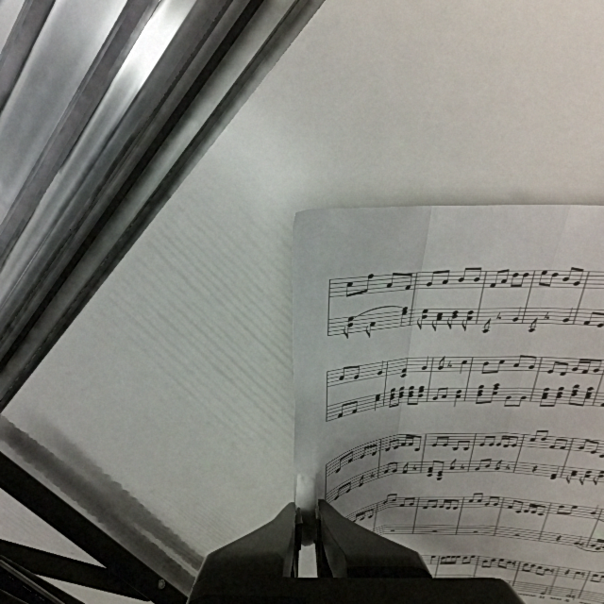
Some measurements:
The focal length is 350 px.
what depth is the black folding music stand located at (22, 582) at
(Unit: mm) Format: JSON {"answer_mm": 173}
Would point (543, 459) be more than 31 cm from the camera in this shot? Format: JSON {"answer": false}
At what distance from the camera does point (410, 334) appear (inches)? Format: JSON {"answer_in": 5.9}
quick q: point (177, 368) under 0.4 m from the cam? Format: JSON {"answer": true}
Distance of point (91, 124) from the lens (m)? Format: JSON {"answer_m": 0.137}
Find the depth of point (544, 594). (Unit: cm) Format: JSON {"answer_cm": 20.2}
